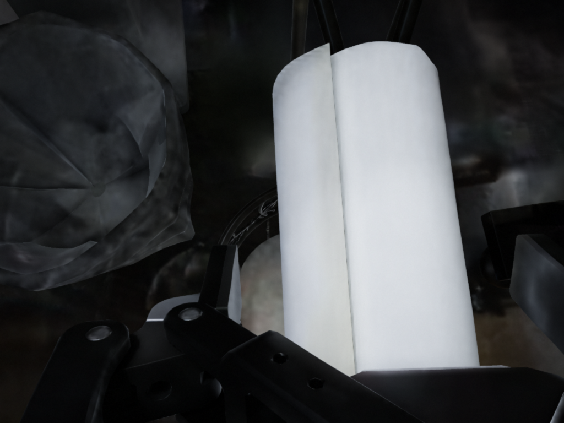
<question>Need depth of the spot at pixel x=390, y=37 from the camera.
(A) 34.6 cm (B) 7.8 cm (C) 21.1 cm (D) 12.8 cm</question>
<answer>C</answer>
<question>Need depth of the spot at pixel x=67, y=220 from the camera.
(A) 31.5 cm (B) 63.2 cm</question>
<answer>B</answer>
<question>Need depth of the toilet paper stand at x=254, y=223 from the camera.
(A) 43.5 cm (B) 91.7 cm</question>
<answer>A</answer>
